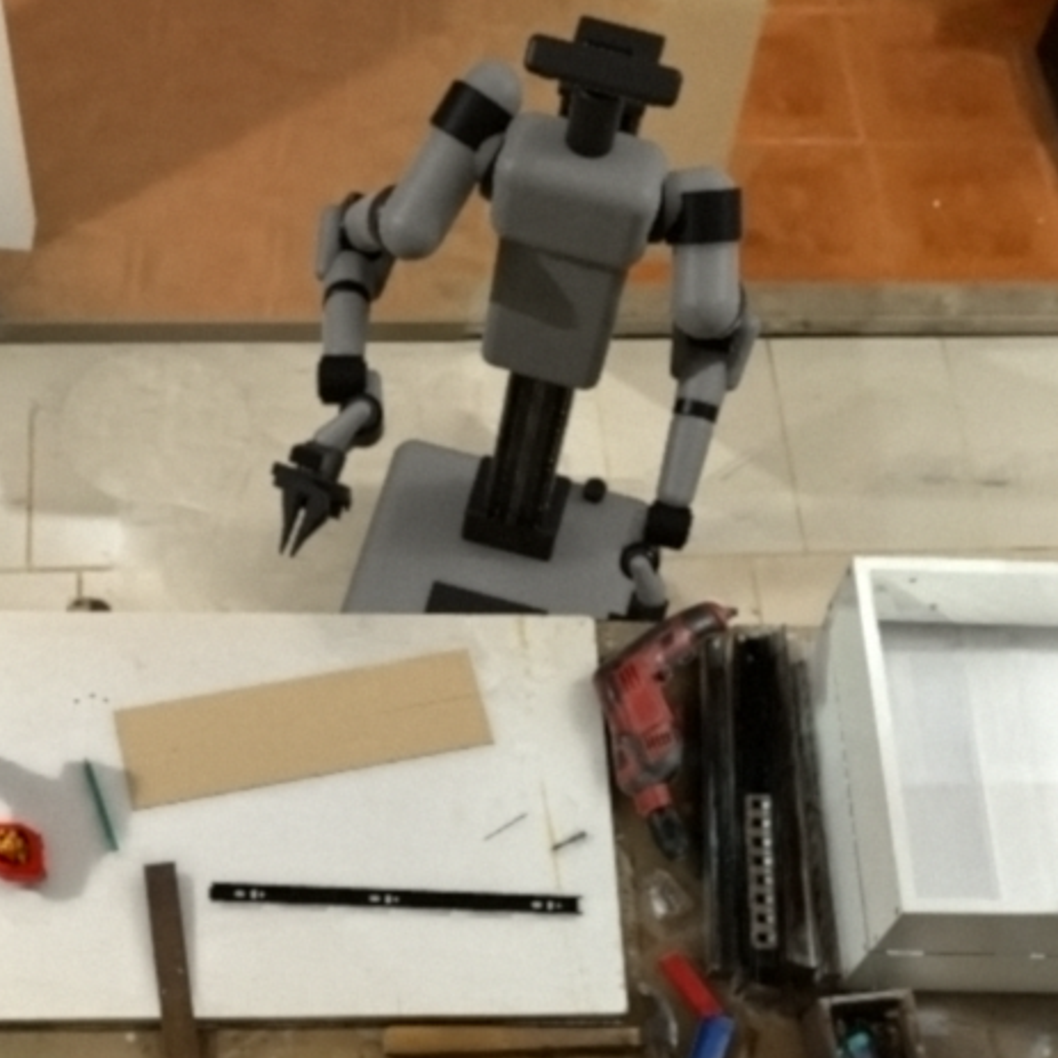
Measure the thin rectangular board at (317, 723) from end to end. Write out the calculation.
Real span ≈ 45.1 cm
Edge pixels: (123, 760), (479, 694)
Apparent span = √((479 - 123)² + (760 - 694)²) = 362 px
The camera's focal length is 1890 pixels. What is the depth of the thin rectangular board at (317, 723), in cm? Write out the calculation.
Depth = focal length · real span / apparent span = 1890 · 45.1 / 362 = 235.5 cm
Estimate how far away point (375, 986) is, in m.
2.206
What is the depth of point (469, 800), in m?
2.318
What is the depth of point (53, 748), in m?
2.305
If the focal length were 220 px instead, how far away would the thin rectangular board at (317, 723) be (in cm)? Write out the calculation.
Depth = focal length · real span / apparent span = 220 · 45.1 / 362 = 27.4 cm
